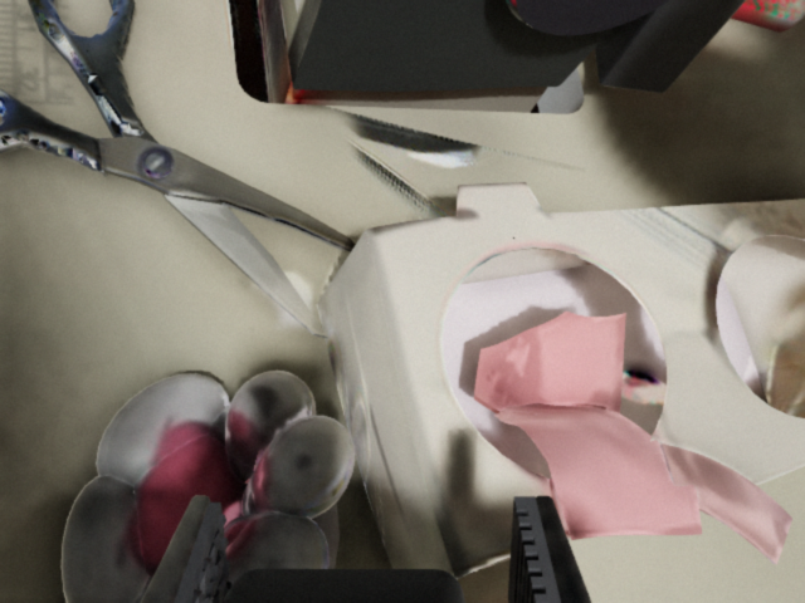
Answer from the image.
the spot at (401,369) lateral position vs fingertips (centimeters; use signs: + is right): 0.6
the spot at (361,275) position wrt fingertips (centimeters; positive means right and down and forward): (-0.7, -1.6, 10.7)
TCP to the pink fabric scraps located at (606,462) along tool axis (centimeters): 7.2
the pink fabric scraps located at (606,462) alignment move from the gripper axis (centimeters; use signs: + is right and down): (6.4, 2.8)
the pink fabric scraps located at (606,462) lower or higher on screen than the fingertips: higher
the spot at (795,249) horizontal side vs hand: right
